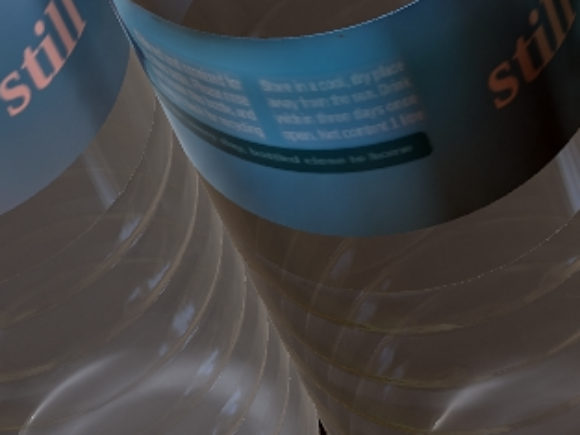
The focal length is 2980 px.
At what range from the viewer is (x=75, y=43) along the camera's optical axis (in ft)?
1.56

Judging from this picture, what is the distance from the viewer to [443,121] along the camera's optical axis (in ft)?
1.46

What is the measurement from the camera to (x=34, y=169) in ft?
1.57

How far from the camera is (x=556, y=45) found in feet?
1.48

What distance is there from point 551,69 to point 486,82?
1.4cm

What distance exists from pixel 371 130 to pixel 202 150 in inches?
1.30

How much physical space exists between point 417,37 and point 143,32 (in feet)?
0.14

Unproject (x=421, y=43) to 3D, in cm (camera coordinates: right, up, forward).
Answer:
(1.9, 2.5, 43.2)

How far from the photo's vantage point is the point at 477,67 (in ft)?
1.44

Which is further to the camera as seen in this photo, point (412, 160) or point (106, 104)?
point (106, 104)

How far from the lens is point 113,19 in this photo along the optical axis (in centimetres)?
49.0

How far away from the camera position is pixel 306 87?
1.426 feet

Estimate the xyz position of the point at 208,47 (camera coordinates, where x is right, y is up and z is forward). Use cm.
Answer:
(-1.2, 2.5, 43.4)

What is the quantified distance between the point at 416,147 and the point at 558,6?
0.03 meters

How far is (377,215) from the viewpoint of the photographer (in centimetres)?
45.7

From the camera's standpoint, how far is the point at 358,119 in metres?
0.44

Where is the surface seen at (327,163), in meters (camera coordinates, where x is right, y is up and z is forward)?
(0.006, 0.008, 0.448)

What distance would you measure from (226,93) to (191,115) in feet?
0.05

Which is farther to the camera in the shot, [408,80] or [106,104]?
[106,104]
